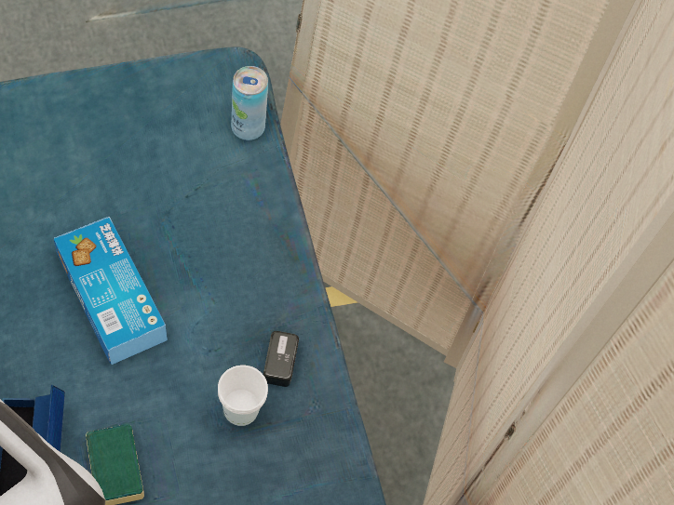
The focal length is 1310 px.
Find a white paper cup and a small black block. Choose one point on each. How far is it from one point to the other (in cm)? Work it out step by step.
White paper cup: pixel (244, 383), depth ≈ 196.6 cm
Small black block: pixel (276, 358), depth ≈ 199.5 cm
Difference in the image plane ≈ 6.1 cm
Depth difference = 199.5 - 196.6 = 2.9 cm
Straight-line distance = √(difference in the image plane² + depth difference²) = √(6.1² + 2.9²) = 6.8 cm
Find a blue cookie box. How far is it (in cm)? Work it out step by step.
Position in the image: (107, 269)
Edge pixels: (79, 227), (141, 351)
Size in pixels = √((141 - 79)² + (351 - 227)²) = 139 px
Actual size ≈ 22.2 cm
Distance = focal length × actual size / size in pixels = 1310 × 22.2 / 139 = 209.2 cm
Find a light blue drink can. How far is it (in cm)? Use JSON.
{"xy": [256, 100], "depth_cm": 210.0}
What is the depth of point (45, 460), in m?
1.470
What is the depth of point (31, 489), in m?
1.477
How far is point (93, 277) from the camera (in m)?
2.026
